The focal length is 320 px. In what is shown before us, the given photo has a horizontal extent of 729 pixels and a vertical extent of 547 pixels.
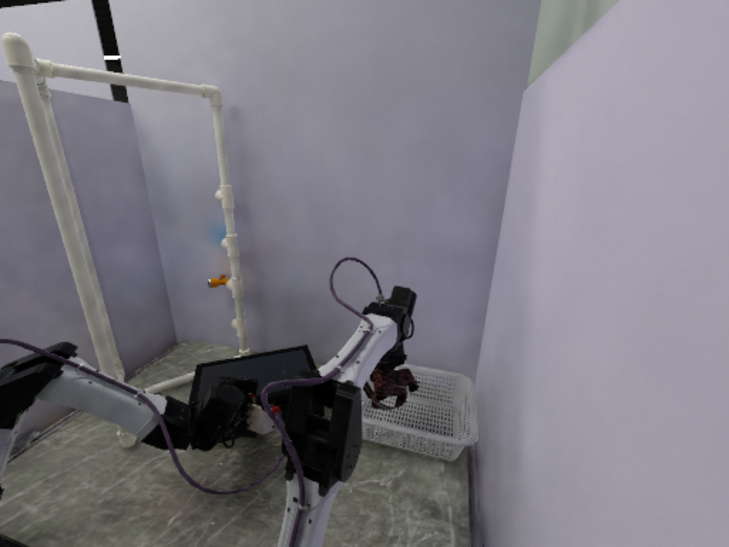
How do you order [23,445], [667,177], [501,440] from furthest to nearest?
1. [23,445]
2. [501,440]
3. [667,177]

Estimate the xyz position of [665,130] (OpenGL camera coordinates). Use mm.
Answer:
(225, 107, -239)

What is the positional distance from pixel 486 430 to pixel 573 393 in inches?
20.10

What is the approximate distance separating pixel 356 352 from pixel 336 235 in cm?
58.0

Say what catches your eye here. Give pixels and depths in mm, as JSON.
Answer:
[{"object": "white plastic basket", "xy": [462, 392], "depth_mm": 965}, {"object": "dark patterned cloth", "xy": [393, 385], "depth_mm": 786}]

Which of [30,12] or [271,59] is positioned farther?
[30,12]

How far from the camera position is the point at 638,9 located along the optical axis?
294 millimetres

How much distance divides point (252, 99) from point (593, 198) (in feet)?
3.06

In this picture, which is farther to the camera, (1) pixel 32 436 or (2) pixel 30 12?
(2) pixel 30 12

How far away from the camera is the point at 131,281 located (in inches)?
44.52

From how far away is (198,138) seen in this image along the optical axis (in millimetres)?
1031

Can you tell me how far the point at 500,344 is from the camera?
724 mm

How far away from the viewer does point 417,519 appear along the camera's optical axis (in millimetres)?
683

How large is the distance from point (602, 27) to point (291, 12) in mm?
779

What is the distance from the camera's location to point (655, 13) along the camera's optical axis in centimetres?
26.7

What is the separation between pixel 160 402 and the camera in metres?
0.61

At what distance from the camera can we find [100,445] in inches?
33.08

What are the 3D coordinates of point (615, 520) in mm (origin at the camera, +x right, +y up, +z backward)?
(196, -193, -251)
